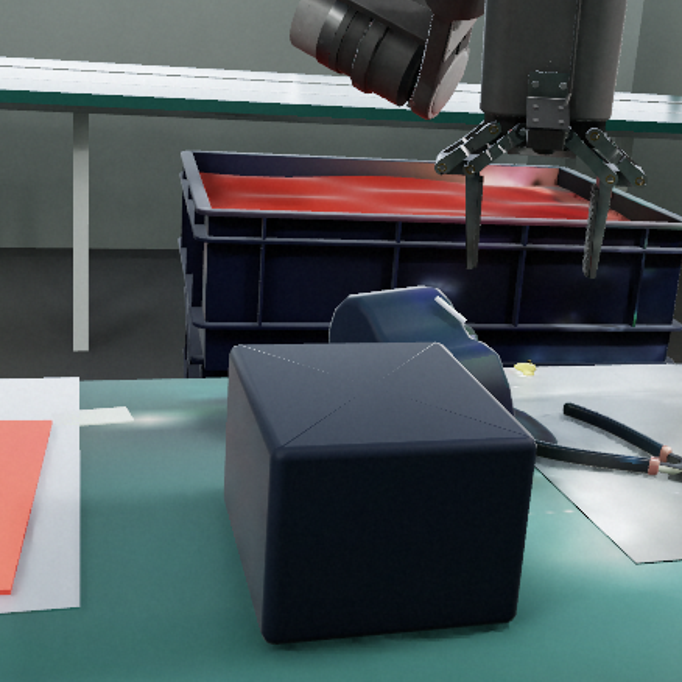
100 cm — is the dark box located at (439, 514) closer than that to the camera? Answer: yep
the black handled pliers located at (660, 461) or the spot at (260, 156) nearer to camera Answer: The black handled pliers located at (660, 461) is closest.
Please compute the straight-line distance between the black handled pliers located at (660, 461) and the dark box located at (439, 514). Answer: I get 25.8 cm.
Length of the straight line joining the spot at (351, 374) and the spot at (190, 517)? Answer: Approximately 11.9 cm.
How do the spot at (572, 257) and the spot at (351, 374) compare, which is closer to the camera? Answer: The spot at (351, 374), I think.
